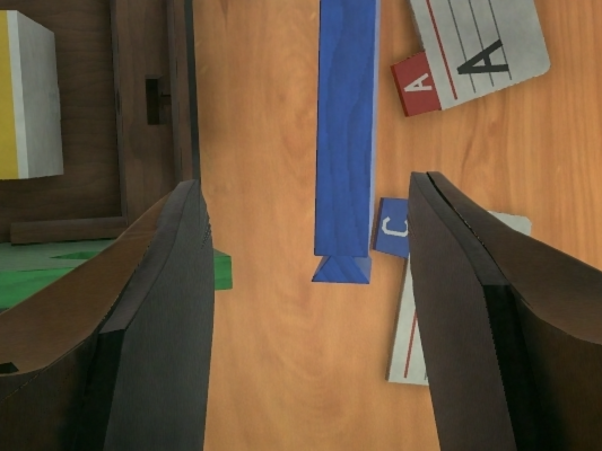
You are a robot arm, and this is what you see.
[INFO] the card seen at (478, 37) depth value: 0.391 m.
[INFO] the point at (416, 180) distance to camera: 0.138 m.
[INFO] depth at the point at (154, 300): 0.097 m.
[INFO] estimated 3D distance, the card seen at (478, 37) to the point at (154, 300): 0.324 m.
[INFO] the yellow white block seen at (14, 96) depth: 0.268 m.
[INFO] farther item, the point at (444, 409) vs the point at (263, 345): The point at (263, 345).
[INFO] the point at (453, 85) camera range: 0.389 m.
